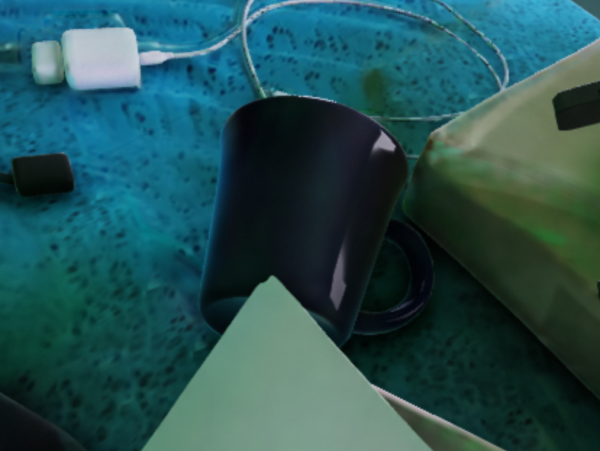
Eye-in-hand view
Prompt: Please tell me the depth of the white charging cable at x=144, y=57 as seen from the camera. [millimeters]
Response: 520 millimeters

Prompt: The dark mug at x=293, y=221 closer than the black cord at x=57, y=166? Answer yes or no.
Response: Yes

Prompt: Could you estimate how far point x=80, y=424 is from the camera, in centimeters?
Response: 38.4 centimeters

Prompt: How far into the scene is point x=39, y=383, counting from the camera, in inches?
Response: 15.5 inches

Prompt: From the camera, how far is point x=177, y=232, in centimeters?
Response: 45.8 centimeters

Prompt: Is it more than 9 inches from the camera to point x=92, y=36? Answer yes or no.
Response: Yes

